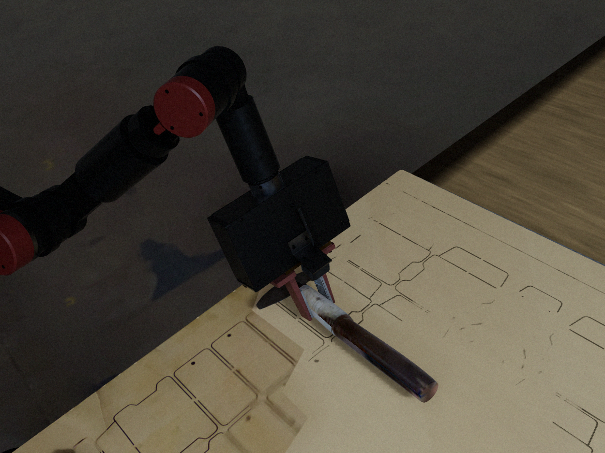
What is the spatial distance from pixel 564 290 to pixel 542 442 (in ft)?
0.693

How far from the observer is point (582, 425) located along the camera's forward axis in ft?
2.212

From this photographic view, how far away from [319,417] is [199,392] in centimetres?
14.9

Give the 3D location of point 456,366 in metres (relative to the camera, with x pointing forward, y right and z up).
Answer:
(0.751, 0.174, -0.158)

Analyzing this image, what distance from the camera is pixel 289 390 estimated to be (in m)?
0.764

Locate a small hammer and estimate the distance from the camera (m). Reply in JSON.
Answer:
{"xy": [325, 314], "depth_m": 0.768}

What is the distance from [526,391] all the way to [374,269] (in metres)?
0.255

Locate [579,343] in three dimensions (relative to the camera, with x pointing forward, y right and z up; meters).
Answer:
(0.748, 0.311, -0.131)

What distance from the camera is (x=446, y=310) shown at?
0.814m

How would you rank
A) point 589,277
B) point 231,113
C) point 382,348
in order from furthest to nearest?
1. point 589,277
2. point 382,348
3. point 231,113

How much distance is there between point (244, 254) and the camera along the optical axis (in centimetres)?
69.8

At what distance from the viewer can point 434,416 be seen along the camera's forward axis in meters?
0.710

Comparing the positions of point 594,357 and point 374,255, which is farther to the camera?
point 374,255

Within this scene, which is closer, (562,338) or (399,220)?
(562,338)

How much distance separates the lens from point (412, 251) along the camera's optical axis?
35.40 inches

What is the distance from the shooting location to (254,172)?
0.688 meters

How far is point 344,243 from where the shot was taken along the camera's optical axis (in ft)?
3.059

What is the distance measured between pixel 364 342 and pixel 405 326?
0.323ft
